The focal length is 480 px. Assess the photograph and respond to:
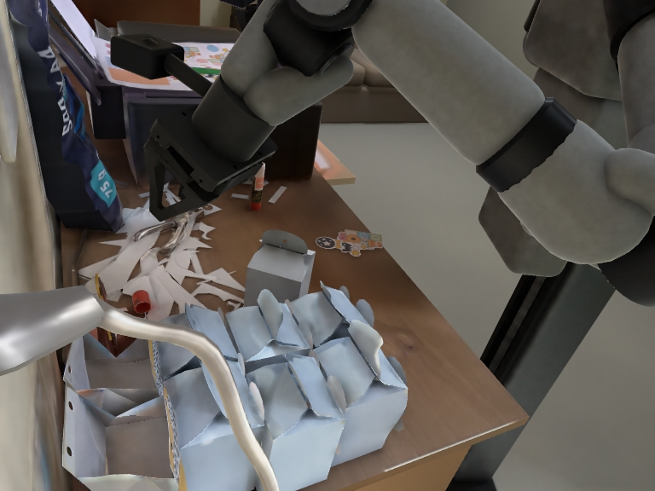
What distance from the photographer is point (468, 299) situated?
2.19 meters

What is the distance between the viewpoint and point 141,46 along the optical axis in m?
0.36

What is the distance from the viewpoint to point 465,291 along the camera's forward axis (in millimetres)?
2237

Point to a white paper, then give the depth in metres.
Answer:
(74, 14), 0.824 metres

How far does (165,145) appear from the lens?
35.5 cm

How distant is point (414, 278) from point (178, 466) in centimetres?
199.9

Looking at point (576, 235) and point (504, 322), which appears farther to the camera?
point (504, 322)

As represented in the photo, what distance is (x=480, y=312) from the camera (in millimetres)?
2131

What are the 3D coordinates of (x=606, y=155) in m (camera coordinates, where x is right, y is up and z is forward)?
(0.164, 0.053, 0.281)

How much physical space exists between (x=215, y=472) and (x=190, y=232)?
0.40 meters

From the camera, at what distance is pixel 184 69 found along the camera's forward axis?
0.38 metres

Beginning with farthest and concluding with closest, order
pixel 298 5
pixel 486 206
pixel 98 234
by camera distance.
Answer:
pixel 486 206, pixel 98 234, pixel 298 5

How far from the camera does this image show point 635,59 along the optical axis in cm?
38.1

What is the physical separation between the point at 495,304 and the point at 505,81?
206.2cm

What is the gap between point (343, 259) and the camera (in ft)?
2.36

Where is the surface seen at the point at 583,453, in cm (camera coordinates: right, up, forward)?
(85.8, -69.8, 160.0)

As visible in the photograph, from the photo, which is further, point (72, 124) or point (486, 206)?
point (486, 206)

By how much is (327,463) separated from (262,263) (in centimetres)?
21.2
